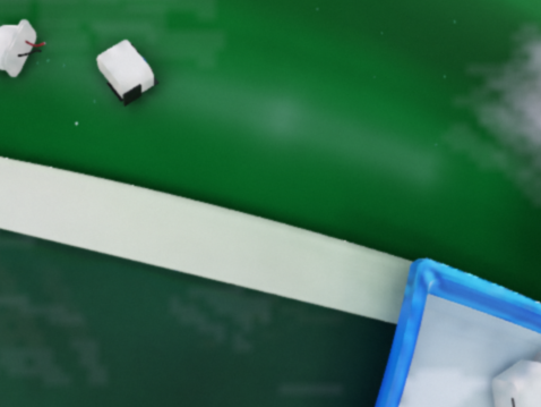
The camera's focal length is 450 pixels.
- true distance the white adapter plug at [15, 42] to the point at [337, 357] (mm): 276
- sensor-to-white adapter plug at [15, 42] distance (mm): 236
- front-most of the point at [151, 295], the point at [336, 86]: point at [151, 295]
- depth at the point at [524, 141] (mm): 353
